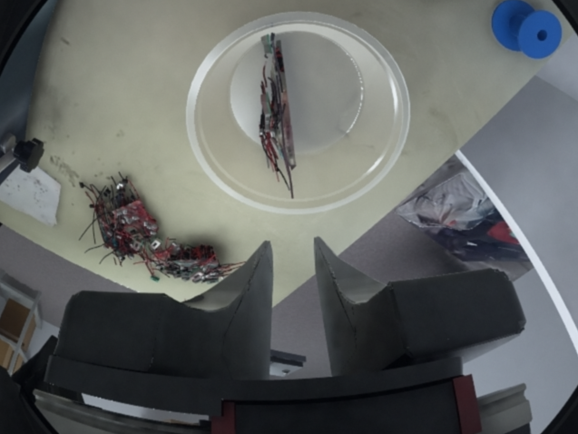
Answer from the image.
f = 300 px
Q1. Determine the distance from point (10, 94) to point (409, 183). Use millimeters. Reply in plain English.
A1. Just about 362 mm.

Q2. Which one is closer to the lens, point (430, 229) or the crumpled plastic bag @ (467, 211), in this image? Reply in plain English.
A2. Should be the crumpled plastic bag @ (467, 211).

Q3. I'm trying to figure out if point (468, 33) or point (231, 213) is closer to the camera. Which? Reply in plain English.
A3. It's point (468, 33).

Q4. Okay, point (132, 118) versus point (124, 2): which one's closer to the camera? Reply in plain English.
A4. Point (124, 2).

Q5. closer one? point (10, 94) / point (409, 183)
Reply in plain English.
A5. Point (10, 94) is closer to the camera.

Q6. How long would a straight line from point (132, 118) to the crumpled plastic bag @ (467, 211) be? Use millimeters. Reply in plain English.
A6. Close to 975 mm.

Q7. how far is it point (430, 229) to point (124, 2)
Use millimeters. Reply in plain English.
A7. The distance is about 1183 mm.

